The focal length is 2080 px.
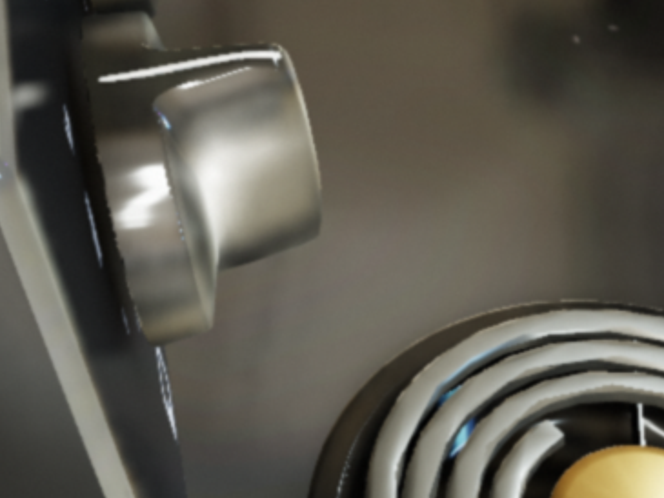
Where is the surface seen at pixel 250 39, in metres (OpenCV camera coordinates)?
(-0.026, -0.067, 0.666)

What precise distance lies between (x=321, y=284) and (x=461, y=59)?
113mm

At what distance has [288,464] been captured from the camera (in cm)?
55.5

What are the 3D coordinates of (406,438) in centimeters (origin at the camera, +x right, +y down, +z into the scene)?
(2.0, 5.0, 54.7)

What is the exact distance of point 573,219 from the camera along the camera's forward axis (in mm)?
632

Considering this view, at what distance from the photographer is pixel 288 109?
0.299 meters

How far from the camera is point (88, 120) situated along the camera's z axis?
0.315m

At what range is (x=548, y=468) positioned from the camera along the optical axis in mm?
597

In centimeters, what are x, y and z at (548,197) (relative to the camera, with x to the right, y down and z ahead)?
(6.6, -1.6, 63.7)

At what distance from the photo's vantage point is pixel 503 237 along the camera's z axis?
623 mm

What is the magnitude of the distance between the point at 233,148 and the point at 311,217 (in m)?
0.026

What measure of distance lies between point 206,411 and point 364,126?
4.93 inches

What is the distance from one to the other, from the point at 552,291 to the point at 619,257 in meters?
0.028

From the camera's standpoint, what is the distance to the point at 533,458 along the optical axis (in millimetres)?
548

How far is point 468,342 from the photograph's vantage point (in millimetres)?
573

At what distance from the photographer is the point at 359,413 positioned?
1.860ft
